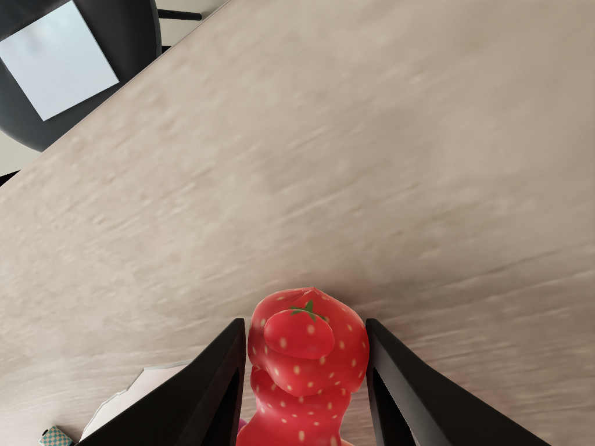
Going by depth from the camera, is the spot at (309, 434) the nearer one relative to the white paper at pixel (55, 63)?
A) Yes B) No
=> A)
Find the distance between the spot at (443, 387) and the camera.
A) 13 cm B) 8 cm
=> B)
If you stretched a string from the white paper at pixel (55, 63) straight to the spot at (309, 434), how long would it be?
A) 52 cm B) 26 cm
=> A)
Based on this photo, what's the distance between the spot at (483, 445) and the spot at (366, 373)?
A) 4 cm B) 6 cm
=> B)
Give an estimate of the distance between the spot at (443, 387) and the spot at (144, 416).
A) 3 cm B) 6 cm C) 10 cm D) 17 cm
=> B)
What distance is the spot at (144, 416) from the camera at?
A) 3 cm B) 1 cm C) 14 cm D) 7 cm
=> D)
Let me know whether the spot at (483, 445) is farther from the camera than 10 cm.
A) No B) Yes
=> A)
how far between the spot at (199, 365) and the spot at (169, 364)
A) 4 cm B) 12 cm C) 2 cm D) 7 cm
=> D)
